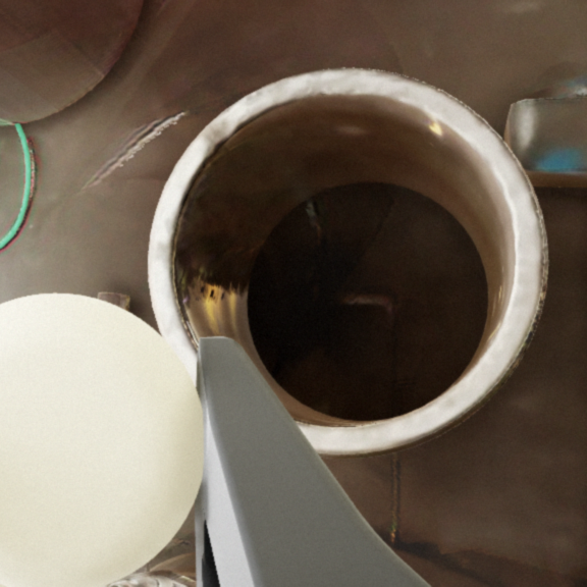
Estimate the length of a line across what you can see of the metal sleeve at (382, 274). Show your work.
Actual size ≈ 11.3 cm
Opposite edges: (179, 160), (523, 353)
Apparent size = √((523 − 179)² + (353 − 160)²) = 394 px
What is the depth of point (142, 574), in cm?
32.0
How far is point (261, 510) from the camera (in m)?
0.07
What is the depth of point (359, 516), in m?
0.07
